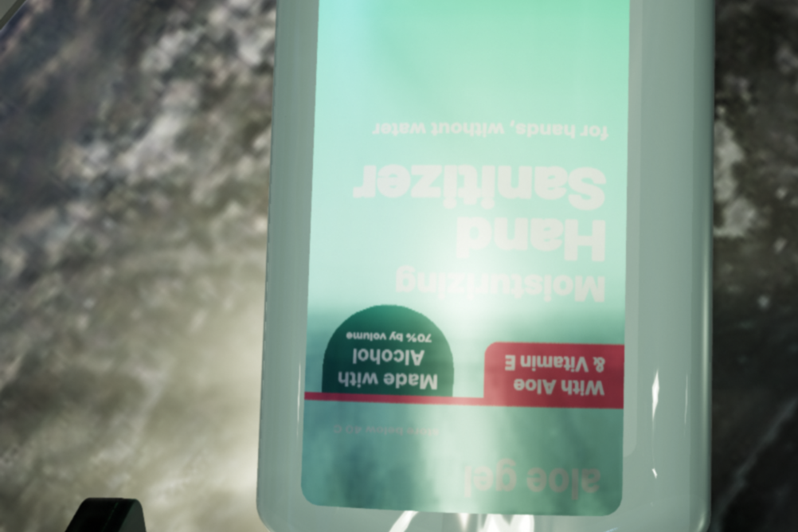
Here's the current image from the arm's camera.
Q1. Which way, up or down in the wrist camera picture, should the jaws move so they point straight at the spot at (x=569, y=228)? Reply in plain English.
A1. Needs to go up.

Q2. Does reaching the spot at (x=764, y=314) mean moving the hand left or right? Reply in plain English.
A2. Right.

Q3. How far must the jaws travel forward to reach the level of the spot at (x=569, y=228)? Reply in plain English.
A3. Estimated 2.8 cm.

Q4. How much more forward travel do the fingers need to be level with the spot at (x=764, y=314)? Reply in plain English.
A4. 5.8 cm forward.

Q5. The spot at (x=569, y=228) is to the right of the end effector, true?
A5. yes

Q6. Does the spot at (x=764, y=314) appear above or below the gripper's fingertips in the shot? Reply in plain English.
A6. The spot at (x=764, y=314) appears above the gripper's fingertips in the shot.

